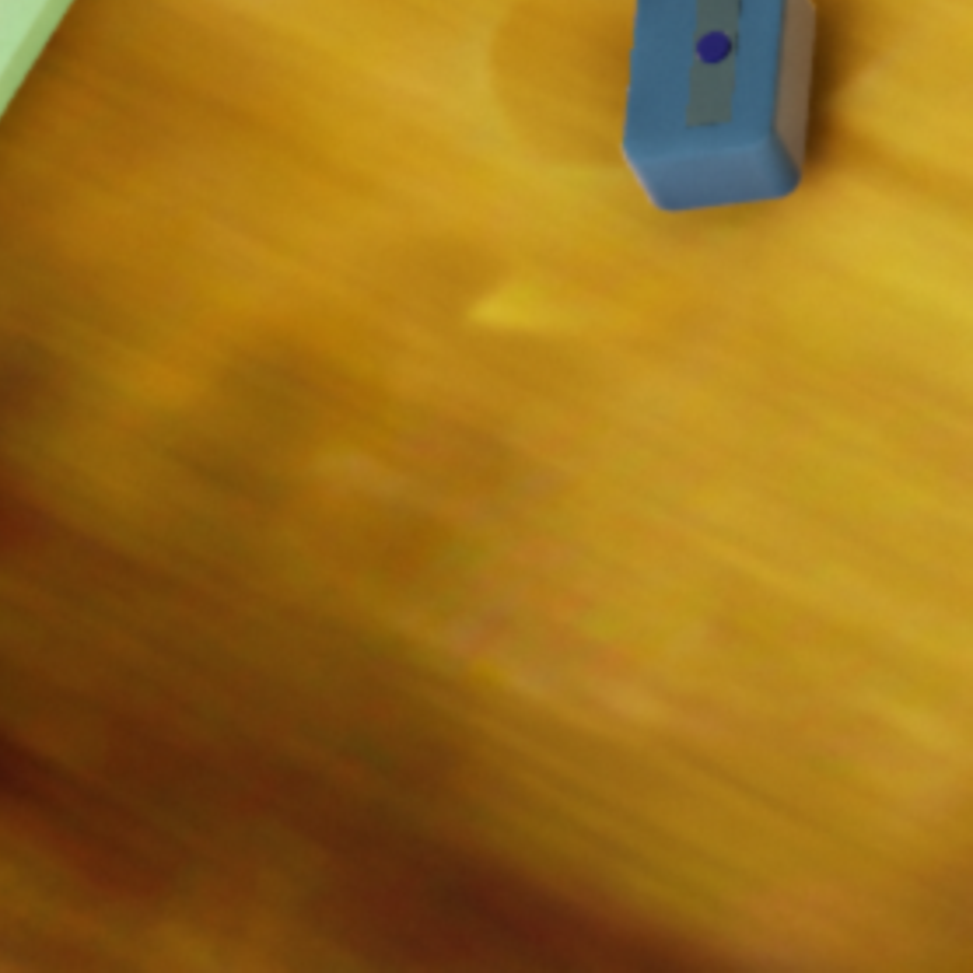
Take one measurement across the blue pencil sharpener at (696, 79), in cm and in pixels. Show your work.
True size: about 1.9 cm
Edges: (630, 74), (807, 89)
Size in the image = sqrt((807 - 630)^2 + (89 - 74)^2) = 178 px
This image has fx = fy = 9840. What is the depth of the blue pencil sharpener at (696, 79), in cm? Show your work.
Depth = focal length * true size / size in the image = 9840 * 1.9 / 178 = 105.0 cm
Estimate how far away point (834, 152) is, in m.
1.083
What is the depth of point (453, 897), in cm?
104.7
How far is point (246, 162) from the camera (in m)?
1.116
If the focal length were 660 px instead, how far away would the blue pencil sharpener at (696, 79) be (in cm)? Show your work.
Depth = focal length * true size / size in the image = 660 * 1.9 / 178 = 7.0 cm
